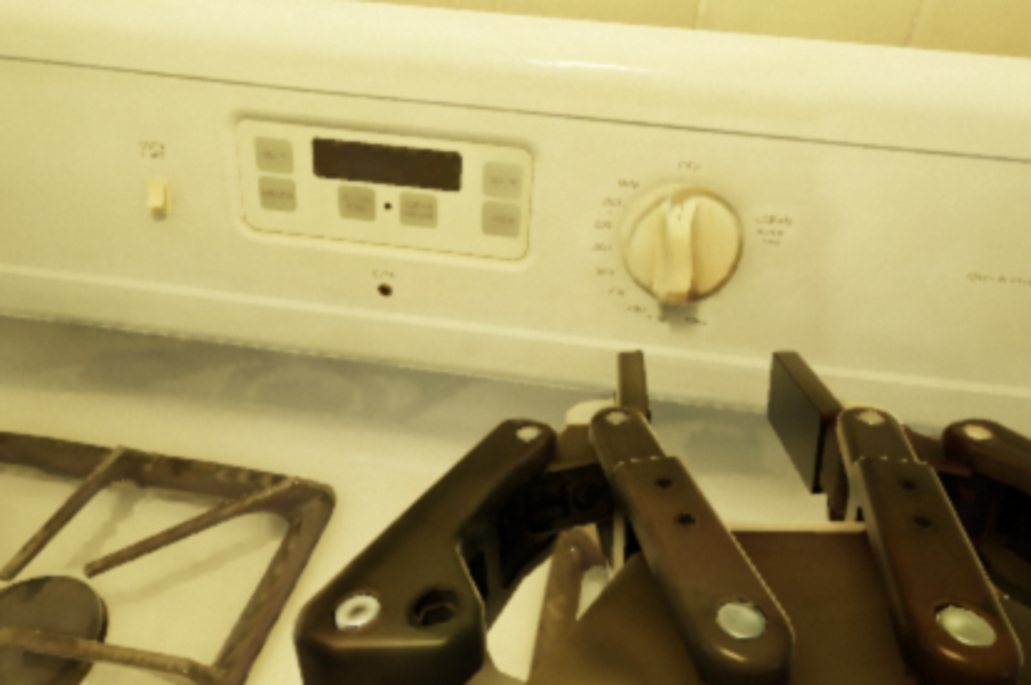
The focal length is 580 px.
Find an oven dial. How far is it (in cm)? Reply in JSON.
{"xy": [691, 254], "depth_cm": 24.6}
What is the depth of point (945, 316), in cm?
26.6
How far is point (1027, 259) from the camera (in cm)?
25.3
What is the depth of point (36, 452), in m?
0.376
